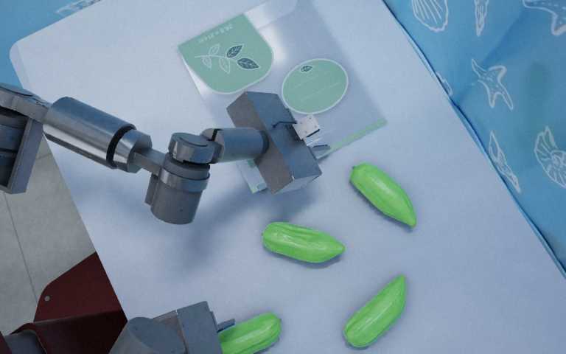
Behind the spot at 13,168, at a greater camera distance, sits the spot at 216,91, by 0.259 metres.
The photo places the green bitter melon at 368,321 at a depth of 0.729 metres.
As far as I can tell, the spot at 256,155 is 0.640 metres from the camera.
As far as I can tell, the spot at 41,211 is 1.592 metres from the camera.
The range from the camera to the spot at 402,262 is 0.793 metres.
